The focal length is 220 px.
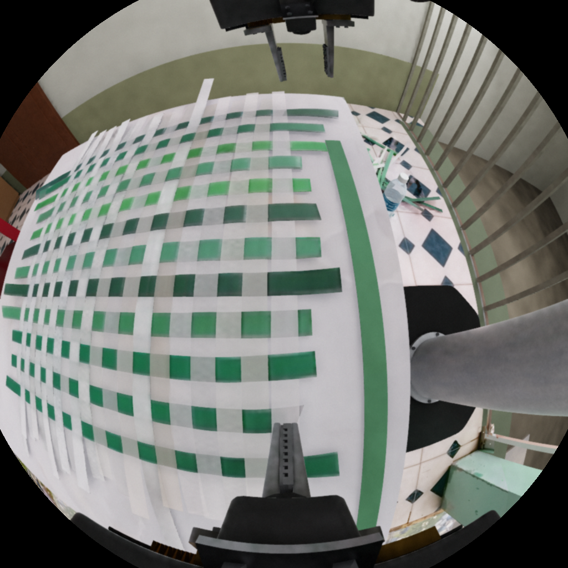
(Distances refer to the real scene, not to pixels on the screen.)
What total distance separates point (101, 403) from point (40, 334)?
0.438 ft

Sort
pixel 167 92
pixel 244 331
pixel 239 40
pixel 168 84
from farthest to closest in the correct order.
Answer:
pixel 167 92 → pixel 168 84 → pixel 239 40 → pixel 244 331

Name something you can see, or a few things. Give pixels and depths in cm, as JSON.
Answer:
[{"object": "green strip", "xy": [374, 325], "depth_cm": 14.0}]

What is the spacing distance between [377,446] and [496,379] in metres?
0.30

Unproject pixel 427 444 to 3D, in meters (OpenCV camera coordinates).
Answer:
(0.431, 0.481, 0.436)

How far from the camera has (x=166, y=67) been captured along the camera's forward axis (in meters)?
0.68

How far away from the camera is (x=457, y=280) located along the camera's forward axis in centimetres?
64.8

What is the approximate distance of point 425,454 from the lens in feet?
1.51

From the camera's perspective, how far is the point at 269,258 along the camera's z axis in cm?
15.6

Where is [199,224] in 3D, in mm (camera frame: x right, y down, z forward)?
(-68, -49, 166)

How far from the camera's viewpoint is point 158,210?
0.567 feet

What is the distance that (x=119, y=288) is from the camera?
5.86 inches

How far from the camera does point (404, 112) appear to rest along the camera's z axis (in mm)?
1009

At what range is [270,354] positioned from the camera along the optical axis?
13.5 centimetres

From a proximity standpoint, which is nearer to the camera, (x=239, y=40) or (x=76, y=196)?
(x=76, y=196)

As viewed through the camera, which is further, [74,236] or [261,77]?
[261,77]

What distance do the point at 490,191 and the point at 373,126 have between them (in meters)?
1.06

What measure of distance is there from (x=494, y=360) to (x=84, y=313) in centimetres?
54.4
